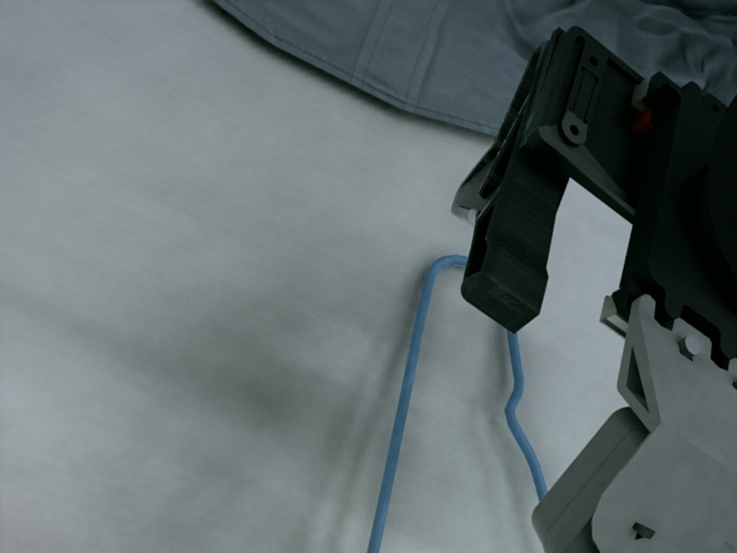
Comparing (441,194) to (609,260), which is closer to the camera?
(441,194)

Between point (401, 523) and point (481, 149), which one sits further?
point (481, 149)

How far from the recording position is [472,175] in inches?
16.70

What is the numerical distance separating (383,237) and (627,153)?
0.16m

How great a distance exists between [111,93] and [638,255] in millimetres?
227

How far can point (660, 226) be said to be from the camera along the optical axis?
0.32 metres

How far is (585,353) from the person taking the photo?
529mm

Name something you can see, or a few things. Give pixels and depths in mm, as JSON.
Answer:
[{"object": "empty blue hanger", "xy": [424, 303], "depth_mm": 485}]

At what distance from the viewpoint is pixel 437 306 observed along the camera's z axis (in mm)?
498

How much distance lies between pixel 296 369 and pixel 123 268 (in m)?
0.07

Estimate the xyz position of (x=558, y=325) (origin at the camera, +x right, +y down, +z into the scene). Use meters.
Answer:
(0.081, 0.021, 0.528)

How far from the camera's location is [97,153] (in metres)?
0.45

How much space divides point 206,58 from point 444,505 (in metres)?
0.20

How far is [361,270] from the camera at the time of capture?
486 mm

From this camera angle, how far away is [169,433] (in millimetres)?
417

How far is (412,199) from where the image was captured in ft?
1.69

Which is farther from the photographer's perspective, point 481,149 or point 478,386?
point 481,149

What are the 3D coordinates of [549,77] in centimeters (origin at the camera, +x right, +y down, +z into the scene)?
(5.2, -5.7, 35.3)
